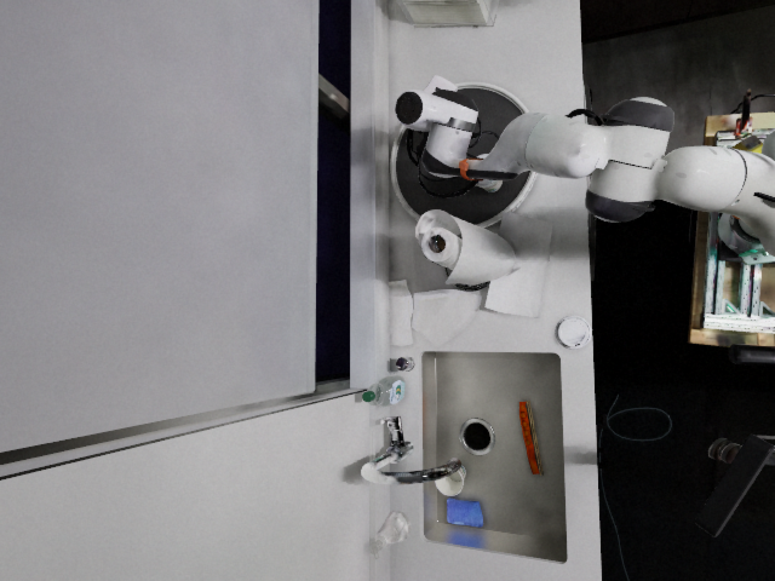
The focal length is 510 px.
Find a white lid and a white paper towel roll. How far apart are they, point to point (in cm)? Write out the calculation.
White lid: at (572, 334), depth: about 135.1 cm
White paper towel roll: at (471, 257), depth: about 126.1 cm
Gap across the image: about 34.8 cm
Depth gap = 135.1 - 126.1 = 9.0 cm
Total distance = sqrt(gap across the image^2 + depth gap^2) = sqrt(34.8^2 + 9.0^2) = 35.9 cm
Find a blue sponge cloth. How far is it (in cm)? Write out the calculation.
Location: (471, 513)
Opposite edges: (446, 510), (481, 514)
Span in the image = sqrt((481 - 446)^2 + (514 - 510)^2) = 35 px
Real span: about 11.1 cm
Depth = focal length * real span / span in the image = 510 * 11.1 / 35 = 161.7 cm
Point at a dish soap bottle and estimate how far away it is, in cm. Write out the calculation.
Location: (390, 392)
Opposite edges: (386, 376), (386, 406)
Span in the image = 406 - 376 = 30 px
Real span: about 8.3 cm
Depth = focal length * real span / span in the image = 510 * 8.3 / 30 = 141.1 cm
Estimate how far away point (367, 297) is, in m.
1.50
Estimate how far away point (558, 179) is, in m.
1.41
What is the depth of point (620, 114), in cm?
86.6
